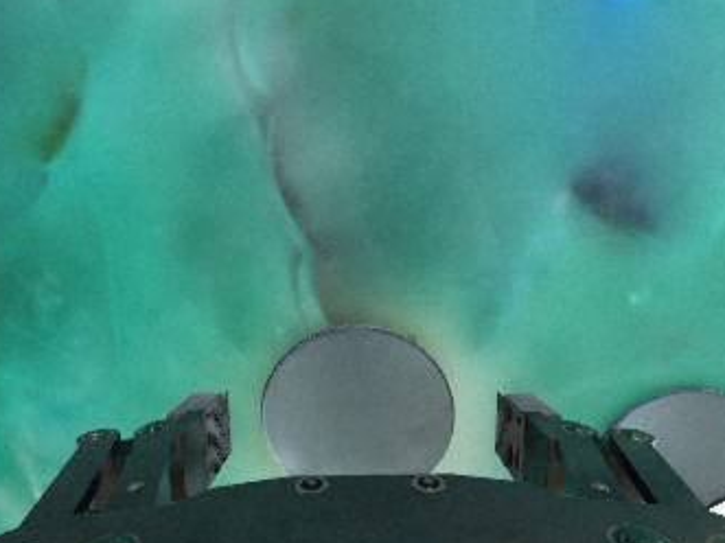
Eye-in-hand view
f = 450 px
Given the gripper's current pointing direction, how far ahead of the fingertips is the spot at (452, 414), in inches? 1.0
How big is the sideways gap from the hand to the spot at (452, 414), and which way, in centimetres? 3.0 to the right
